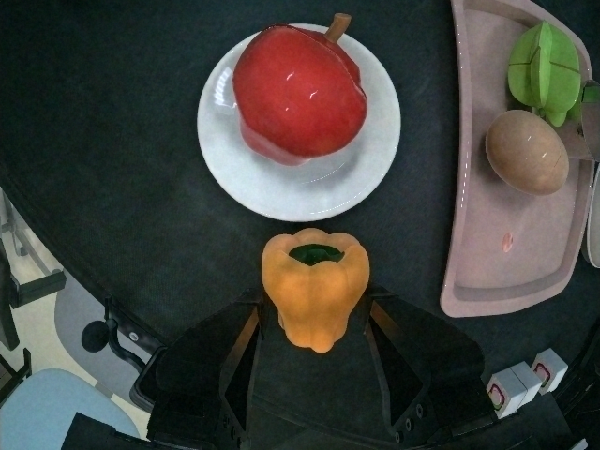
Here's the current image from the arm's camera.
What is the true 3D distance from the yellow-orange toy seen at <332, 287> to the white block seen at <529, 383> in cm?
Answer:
24 cm
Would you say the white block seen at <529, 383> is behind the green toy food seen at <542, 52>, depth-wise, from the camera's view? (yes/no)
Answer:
yes
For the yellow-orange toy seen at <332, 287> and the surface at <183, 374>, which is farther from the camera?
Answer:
the yellow-orange toy seen at <332, 287>
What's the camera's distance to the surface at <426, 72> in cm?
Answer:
12 cm
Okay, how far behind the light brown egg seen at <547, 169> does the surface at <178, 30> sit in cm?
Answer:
2 cm
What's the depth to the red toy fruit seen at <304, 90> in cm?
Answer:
8 cm
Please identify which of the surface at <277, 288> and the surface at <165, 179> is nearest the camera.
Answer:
the surface at <277, 288>
